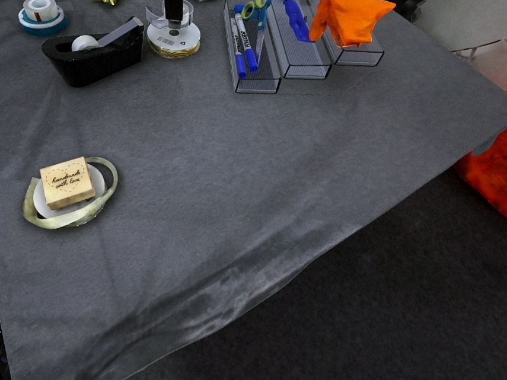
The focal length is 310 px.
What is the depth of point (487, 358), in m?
1.001
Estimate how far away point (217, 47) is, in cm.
60.5
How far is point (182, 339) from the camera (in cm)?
32.7
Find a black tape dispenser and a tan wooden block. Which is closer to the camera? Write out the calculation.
Black tape dispenser: pixel (82, 70), depth ≈ 48.0 cm
Tan wooden block: pixel (69, 189), depth ≈ 36.0 cm
Depths: 36.0 < 48.0
Closer to the camera: tan wooden block
